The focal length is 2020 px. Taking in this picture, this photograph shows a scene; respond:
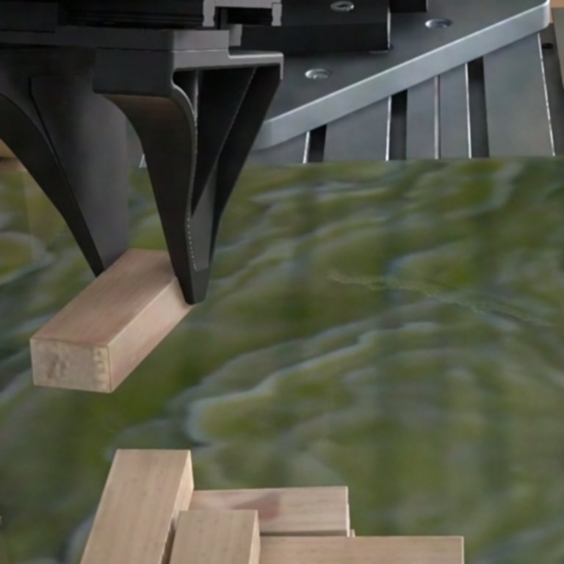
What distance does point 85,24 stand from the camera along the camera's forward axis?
54.5 cm

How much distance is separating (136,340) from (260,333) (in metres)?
0.251

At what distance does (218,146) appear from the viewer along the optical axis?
0.596m

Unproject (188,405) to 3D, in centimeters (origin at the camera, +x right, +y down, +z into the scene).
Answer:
(-3.6, 4.8, 78.7)

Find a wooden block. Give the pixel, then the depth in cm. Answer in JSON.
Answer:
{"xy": [83, 342], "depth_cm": 56.6}

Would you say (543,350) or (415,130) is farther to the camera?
(415,130)

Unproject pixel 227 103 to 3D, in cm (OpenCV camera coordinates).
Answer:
(-1.6, -5.3, 59.4)

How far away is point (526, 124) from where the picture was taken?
99.8 cm

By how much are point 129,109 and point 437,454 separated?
0.819 feet

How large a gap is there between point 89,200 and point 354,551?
0.134m

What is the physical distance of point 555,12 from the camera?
1.127m

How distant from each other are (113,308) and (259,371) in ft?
0.731

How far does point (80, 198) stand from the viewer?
0.597 m

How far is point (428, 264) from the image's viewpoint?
875 millimetres

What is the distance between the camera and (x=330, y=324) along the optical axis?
0.835 m

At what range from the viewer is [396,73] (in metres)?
1.035

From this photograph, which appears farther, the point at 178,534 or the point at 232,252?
the point at 232,252

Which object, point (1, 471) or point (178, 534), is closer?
point (178, 534)
